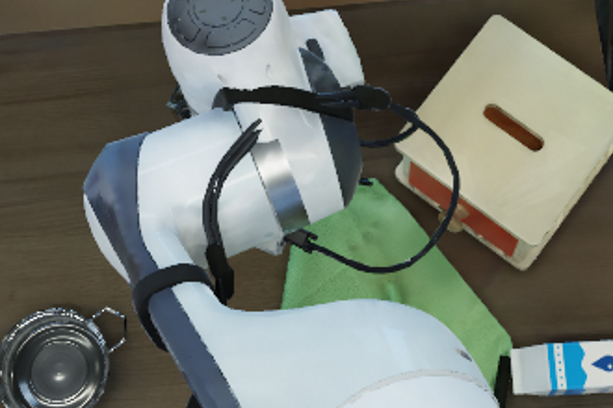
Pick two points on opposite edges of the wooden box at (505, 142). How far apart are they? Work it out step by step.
True span: about 15.2 cm
Edge pixels: (432, 90), (579, 196)
Apparent span = sqrt((579 - 432)^2 + (196 - 90)^2) = 181 px
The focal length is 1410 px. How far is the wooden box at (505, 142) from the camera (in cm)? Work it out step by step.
Distance from the camera = focal length * true span / apparent span = 1410 * 15.2 / 181 = 118.4 cm
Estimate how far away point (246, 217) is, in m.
0.900
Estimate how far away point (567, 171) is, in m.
1.181
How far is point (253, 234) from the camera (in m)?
0.911
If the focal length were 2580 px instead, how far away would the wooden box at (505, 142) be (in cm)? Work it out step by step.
Distance from the camera = focal length * true span / apparent span = 2580 * 15.2 / 181 = 216.7 cm
